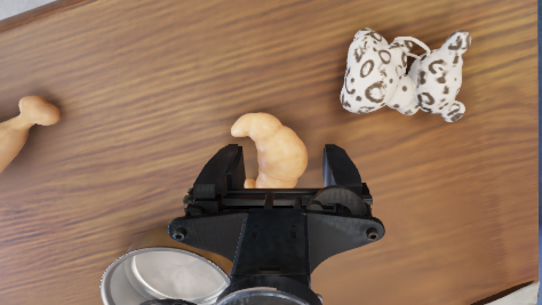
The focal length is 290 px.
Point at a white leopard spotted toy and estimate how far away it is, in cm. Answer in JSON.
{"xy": [375, 72], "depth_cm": 15.3}
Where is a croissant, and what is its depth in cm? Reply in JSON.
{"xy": [266, 129], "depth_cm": 18.5}
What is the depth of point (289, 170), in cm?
18.6
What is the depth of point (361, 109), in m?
0.163
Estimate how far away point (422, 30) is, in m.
0.183
